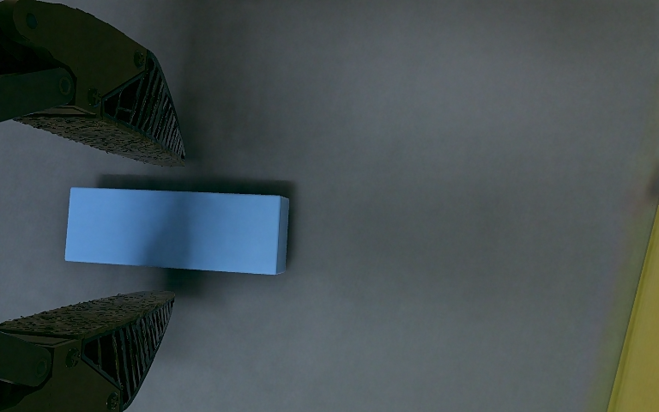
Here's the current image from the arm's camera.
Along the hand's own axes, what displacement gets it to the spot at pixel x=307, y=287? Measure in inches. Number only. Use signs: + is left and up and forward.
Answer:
-2.1, -0.9, 0.2
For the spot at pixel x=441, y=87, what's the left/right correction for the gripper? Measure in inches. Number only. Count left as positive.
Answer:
-4.1
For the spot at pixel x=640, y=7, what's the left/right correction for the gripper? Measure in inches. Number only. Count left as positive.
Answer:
-6.8
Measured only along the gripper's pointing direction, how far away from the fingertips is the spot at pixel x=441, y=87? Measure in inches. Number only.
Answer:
0.2
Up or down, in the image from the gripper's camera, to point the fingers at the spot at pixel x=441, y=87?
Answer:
up
